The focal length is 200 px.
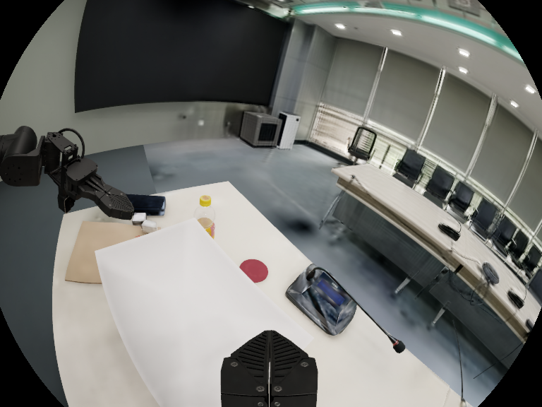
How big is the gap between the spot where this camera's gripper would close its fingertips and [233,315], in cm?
12.8

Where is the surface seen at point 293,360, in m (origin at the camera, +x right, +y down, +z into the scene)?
(0.015, 0.101, 0.100)

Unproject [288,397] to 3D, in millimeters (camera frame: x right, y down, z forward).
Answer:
(9, 98, 67)

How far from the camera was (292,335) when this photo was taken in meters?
0.238

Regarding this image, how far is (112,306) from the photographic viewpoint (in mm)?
196

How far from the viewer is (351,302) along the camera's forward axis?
0.487 m

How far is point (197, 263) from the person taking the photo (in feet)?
1.020

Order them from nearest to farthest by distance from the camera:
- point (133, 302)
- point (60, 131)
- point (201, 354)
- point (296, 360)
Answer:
point (296, 360)
point (201, 354)
point (133, 302)
point (60, 131)

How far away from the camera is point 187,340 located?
0.200m

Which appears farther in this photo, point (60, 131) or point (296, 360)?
point (60, 131)

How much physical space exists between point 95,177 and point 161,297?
308mm

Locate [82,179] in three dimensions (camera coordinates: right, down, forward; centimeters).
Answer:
(-37.8, -4.7, 27.3)

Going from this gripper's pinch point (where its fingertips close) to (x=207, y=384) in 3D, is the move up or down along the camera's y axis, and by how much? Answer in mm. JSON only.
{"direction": "down", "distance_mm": 94}

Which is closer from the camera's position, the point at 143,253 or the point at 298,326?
the point at 298,326

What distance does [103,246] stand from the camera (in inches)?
19.06

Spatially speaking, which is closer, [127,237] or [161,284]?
[161,284]

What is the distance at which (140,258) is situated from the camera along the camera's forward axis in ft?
0.926

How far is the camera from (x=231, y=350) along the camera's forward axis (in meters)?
0.204

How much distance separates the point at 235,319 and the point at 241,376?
0.578 ft

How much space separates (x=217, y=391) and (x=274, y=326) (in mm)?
124

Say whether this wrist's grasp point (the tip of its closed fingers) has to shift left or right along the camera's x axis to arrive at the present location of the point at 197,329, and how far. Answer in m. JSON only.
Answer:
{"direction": "left", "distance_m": 0.097}

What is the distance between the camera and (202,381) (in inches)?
6.23

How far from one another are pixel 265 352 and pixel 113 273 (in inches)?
11.13

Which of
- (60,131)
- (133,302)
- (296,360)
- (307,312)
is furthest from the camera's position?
(307,312)

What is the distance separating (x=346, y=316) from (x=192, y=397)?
18.00 inches

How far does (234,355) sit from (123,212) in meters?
0.352

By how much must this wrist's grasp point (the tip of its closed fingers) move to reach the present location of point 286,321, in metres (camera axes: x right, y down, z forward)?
(0.024, 0.055, 0.117)
